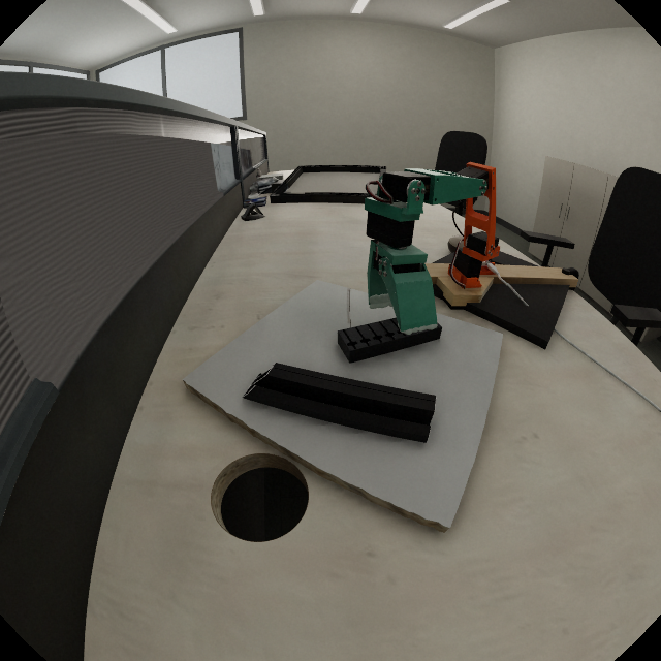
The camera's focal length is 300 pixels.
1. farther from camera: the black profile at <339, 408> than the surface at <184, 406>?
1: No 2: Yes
1
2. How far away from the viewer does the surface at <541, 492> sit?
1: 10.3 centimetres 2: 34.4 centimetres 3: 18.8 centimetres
3
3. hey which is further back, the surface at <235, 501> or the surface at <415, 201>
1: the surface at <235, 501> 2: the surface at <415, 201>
1
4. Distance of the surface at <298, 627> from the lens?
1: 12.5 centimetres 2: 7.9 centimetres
1
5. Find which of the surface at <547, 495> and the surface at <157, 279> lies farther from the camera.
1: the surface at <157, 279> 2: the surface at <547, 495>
1
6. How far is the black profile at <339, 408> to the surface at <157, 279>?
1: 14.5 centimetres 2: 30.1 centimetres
2
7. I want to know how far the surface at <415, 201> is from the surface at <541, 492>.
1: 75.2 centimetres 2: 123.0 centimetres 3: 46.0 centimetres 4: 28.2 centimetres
4
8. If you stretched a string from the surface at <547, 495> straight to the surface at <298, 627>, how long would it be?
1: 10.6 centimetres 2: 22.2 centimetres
2
